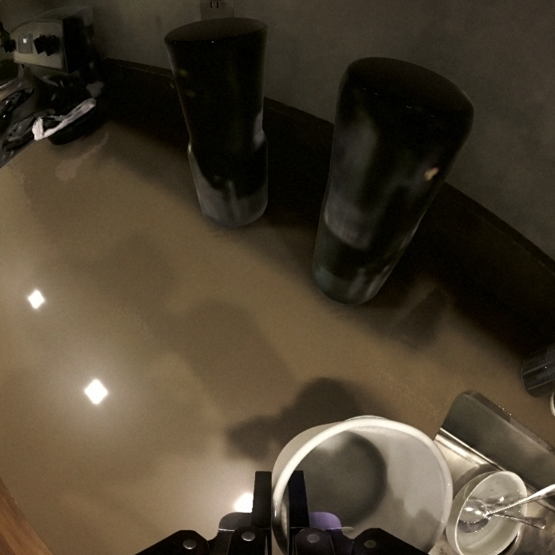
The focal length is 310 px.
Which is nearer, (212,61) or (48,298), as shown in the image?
(212,61)

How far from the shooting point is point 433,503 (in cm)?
10.6

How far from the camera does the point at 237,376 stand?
12.61 inches

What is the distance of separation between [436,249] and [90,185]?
1.886 feet

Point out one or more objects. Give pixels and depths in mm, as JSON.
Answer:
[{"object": "tall dark container", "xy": [237, 159], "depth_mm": 323}, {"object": "white bowl", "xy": [481, 529], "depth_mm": 312}]

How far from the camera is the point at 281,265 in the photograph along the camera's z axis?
0.39 m

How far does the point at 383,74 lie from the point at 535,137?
207 mm

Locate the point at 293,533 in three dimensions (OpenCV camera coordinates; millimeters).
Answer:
(6, 91, 85)

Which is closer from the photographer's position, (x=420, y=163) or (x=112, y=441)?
(x=420, y=163)

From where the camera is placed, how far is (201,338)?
0.34m

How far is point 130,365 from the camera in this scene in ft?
1.05

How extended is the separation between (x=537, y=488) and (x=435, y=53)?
0.75 meters

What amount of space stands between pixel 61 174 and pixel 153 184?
0.23m

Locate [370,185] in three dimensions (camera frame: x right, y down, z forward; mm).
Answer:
(65, -64, 204)

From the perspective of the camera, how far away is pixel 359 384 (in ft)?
1.04

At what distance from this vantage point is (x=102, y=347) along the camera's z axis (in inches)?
12.94

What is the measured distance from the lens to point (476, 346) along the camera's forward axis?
337mm
